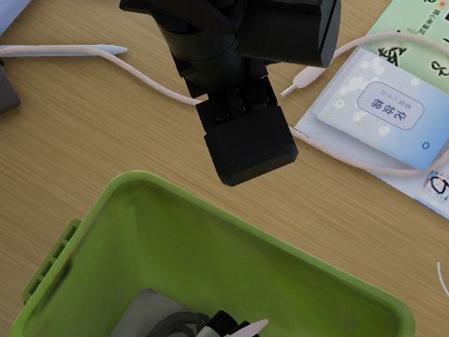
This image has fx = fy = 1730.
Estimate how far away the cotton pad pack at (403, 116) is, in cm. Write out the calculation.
Real size ≈ 11.7 cm
Endpoints: (335, 80), (446, 140)
Size in pixels = √((446 - 335)² + (140 - 80)²) = 126 px
Depth = focal length · real size / size in pixels = 1730 · 11.7 / 126 = 160.6 cm
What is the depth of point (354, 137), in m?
1.576
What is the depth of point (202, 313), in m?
1.454
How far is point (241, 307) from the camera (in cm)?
141.6
